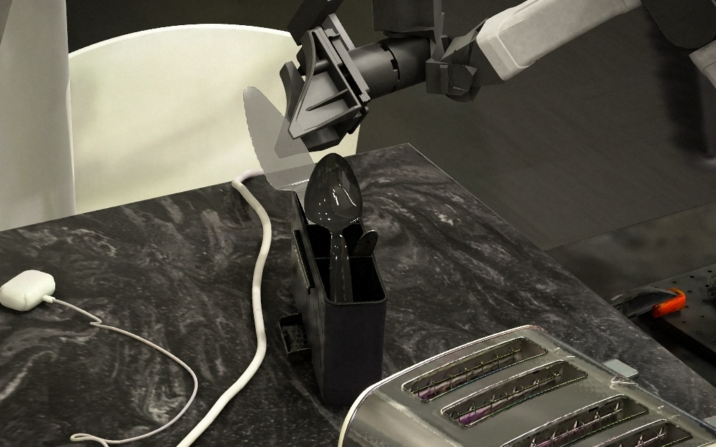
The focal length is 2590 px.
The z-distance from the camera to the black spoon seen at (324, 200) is two hundred fifty-four centimetres.
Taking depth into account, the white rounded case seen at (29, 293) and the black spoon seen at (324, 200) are thirty-two centimetres apart.
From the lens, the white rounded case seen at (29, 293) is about two hundred sixty-two centimetres away.
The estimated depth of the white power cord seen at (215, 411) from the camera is two hundred forty-three centimetres.
